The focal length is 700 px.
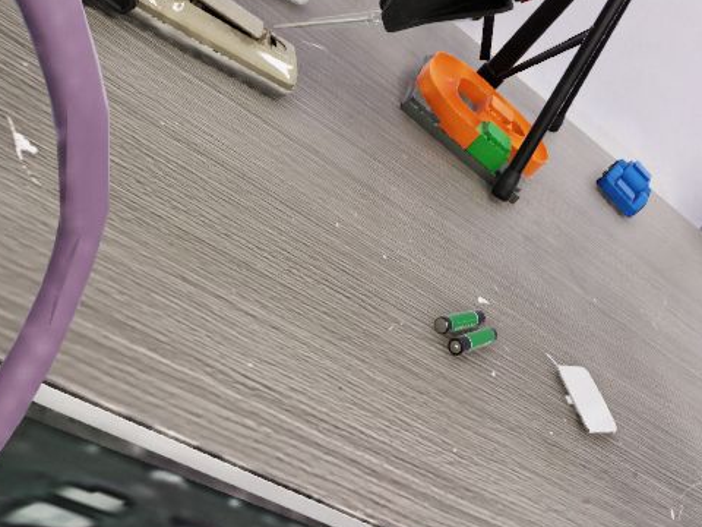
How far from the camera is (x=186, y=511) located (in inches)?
9.55

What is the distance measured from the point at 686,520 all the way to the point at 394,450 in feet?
0.82

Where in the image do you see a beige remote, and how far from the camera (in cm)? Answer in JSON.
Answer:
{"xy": [271, 59], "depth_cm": 44.3}

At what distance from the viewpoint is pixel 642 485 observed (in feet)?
1.44

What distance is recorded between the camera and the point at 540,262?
0.56 metres

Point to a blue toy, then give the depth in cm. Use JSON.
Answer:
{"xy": [623, 177], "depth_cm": 80.5}

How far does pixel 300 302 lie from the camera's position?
0.35m

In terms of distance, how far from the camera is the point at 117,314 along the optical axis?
0.915 ft

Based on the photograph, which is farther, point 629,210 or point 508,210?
point 629,210

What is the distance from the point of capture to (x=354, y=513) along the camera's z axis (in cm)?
28.5

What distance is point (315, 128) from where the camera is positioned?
18.40 inches

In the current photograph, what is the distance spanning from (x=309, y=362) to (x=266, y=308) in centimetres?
3.2

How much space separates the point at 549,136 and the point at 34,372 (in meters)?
0.77

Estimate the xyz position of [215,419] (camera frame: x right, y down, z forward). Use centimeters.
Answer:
(-5.1, 5.9, 27.5)

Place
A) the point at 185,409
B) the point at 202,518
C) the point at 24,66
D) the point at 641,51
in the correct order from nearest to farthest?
the point at 202,518 < the point at 185,409 < the point at 24,66 < the point at 641,51

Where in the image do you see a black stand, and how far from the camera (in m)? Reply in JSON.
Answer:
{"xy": [590, 51], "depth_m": 0.557}

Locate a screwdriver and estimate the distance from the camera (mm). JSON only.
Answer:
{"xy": [331, 21], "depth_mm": 440}

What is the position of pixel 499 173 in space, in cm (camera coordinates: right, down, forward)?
(12.6, -7.6, 58.8)

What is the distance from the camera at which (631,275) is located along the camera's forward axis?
68.0 cm

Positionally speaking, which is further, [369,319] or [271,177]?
[271,177]

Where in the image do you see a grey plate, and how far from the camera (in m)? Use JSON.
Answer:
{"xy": [420, 106], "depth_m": 0.573}
